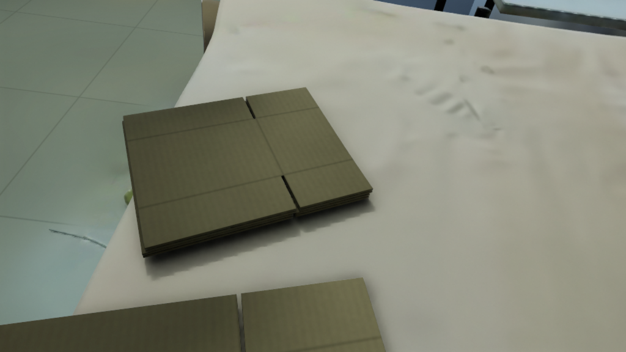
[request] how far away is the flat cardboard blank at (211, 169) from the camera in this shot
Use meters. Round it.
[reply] 0.39
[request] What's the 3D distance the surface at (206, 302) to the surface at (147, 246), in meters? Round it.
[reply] 0.07
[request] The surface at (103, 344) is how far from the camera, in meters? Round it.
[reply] 0.28
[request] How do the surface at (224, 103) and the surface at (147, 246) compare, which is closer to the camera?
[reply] surface at (147, 246)
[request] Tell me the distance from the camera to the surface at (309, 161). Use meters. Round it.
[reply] 0.41
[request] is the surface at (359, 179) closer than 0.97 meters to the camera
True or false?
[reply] True.
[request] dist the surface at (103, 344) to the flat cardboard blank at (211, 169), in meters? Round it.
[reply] 0.17
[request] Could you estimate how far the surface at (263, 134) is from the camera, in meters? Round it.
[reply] 0.43
